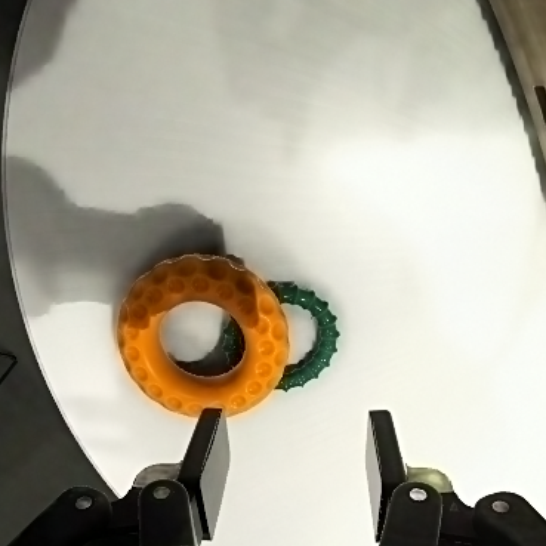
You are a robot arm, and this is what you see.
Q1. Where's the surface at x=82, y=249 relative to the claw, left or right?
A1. Left

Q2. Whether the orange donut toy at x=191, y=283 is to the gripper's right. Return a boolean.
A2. False

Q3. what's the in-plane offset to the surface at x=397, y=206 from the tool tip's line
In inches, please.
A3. 2.0 inches right, then 2.0 inches up

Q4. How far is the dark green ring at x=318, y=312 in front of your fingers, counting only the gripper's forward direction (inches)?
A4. 4.2 inches

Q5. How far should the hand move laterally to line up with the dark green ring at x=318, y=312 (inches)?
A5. 0.3 inches right

